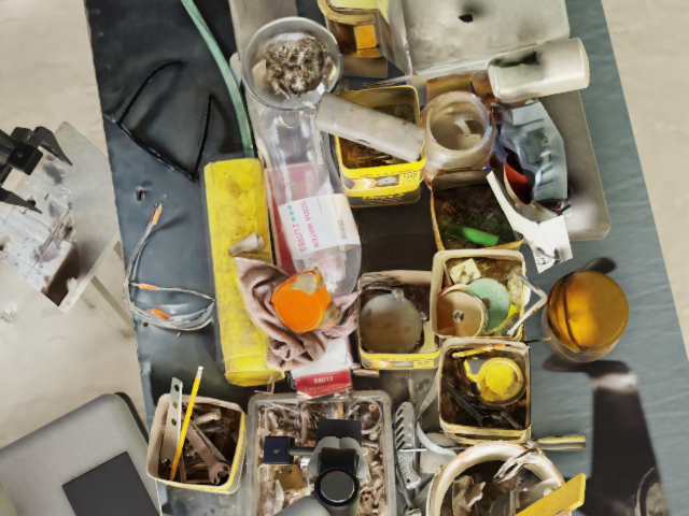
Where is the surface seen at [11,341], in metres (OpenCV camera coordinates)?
(-0.739, 0.185, 3.504)

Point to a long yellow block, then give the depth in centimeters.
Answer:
[236,177], 251.4 centimeters

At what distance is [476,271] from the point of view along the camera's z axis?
7.931 ft

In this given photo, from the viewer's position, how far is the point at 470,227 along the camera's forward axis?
2538 millimetres

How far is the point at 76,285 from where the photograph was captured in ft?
9.619

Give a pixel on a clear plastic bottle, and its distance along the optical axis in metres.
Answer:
[325,245], 2.424 metres

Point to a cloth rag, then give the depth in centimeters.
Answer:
(259,274), 245.5 centimeters

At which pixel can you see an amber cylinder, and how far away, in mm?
(573, 320), 2412 mm

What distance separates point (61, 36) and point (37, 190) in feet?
2.608

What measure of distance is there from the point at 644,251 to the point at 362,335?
1.579ft

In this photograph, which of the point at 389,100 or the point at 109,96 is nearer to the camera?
the point at 389,100

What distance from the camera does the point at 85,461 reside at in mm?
3227

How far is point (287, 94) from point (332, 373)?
45.6 cm

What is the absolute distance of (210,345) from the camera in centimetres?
254.4

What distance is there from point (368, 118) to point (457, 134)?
0.206 meters

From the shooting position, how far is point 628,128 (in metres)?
2.604

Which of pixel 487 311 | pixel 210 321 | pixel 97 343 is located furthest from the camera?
pixel 97 343

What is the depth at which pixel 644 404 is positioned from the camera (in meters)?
2.490

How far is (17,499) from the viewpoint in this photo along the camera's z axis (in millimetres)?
3214

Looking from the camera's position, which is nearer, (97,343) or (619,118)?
(619,118)

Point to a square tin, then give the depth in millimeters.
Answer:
(500, 305), 2351 millimeters

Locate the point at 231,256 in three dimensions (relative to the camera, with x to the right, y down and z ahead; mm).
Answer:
(-177, -3, 2481)
